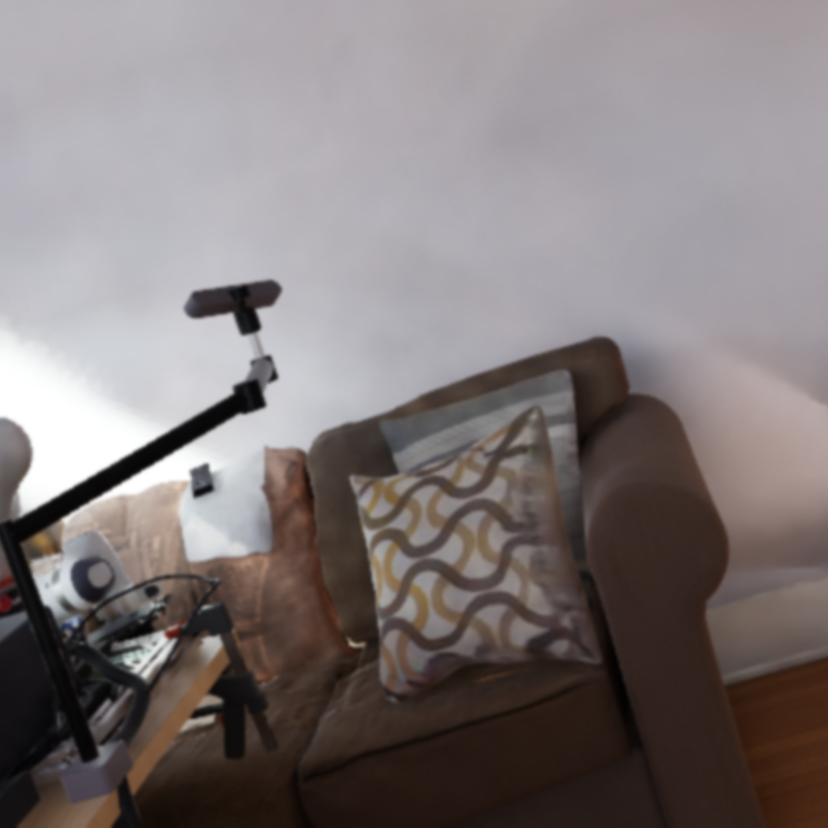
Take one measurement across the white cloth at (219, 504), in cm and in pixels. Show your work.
Real span ~ 18.4 cm
Opposite edges: (180, 509), (266, 499)
Span in pixels = sqrt((266 - 180)**2 + (509 - 499)**2) = 87 px
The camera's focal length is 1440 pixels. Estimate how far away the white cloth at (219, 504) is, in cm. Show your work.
Depth = focal length * real span / span in pixels = 1440 * 18.4 / 87 = 304.6 cm
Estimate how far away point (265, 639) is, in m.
2.89
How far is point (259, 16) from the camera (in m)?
3.10
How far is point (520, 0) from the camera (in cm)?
309.0
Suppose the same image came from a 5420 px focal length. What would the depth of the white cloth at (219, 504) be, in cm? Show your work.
Depth = focal length * real span / span in pixels = 5420 * 18.4 / 87 = 1146.3 cm
